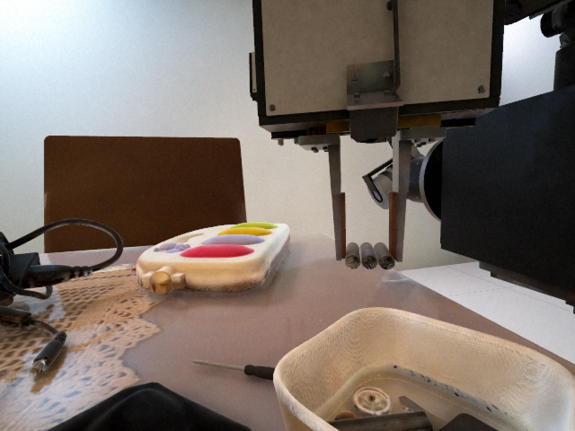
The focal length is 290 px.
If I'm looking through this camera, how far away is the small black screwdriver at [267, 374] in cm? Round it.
16 centimetres
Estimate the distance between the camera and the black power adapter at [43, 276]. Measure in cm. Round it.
28 centimetres
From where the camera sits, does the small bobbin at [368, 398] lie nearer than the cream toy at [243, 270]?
yes
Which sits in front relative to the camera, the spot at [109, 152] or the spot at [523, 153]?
the spot at [523, 153]
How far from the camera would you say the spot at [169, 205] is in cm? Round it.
72 centimetres
